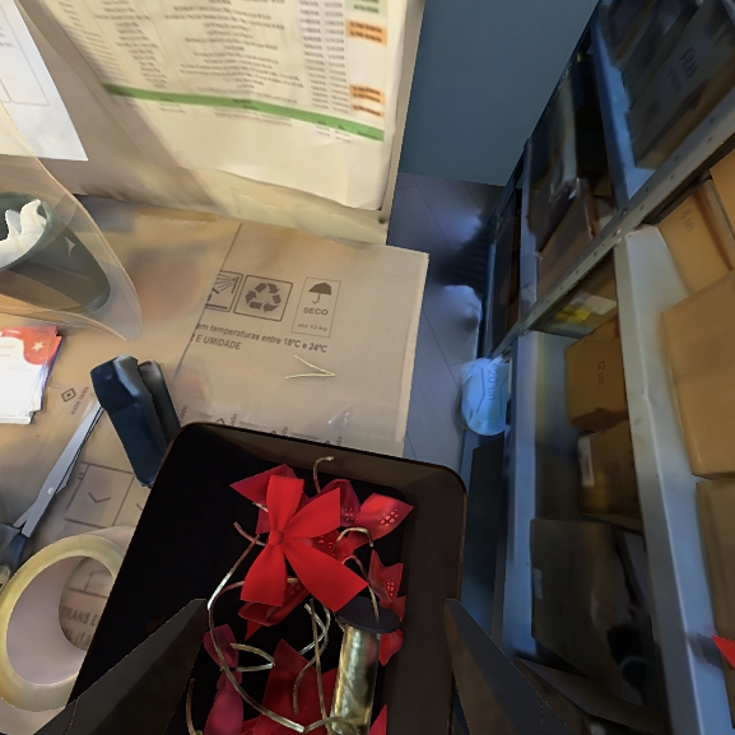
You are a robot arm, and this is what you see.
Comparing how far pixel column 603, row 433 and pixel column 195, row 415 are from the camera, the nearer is pixel column 195, row 415.
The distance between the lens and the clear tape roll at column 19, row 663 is 21.4 centimetres.
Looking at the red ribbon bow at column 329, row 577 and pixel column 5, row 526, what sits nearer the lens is the red ribbon bow at column 329, row 577.
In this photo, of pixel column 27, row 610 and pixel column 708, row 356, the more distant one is pixel column 708, row 356.
